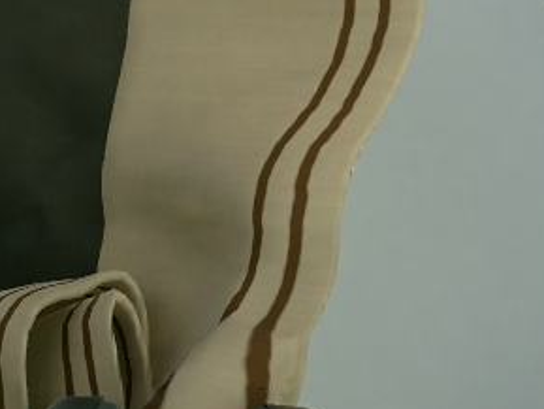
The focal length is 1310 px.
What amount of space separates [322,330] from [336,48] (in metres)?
0.23

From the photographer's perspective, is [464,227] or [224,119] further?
[464,227]

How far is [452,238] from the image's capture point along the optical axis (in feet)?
1.39

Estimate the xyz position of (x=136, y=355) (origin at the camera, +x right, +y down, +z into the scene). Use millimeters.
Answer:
(-14, 16, 136)

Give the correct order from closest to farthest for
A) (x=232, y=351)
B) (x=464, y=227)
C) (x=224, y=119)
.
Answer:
(x=232, y=351), (x=224, y=119), (x=464, y=227)

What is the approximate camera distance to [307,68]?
0.15 metres

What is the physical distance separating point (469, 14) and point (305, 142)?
0.33 m

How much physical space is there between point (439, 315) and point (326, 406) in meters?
0.06

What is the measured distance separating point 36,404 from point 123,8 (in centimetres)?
5.5

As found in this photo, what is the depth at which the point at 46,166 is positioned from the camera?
17.6cm

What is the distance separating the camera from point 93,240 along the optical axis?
16.8cm

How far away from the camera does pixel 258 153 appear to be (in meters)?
0.14

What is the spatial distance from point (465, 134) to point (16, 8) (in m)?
0.28

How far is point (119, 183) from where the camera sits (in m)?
0.17

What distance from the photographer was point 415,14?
0.487ft

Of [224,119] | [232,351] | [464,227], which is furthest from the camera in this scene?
[464,227]

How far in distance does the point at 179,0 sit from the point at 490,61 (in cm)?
30.8

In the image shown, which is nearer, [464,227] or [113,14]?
[113,14]

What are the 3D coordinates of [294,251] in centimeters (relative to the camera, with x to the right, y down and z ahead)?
(0.2, 0.5, 13.3)

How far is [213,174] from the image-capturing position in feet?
0.48

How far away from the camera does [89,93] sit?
0.565ft

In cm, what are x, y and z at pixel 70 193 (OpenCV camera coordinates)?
(-2.7, -0.1, 17.3)

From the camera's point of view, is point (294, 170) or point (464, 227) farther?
point (464, 227)
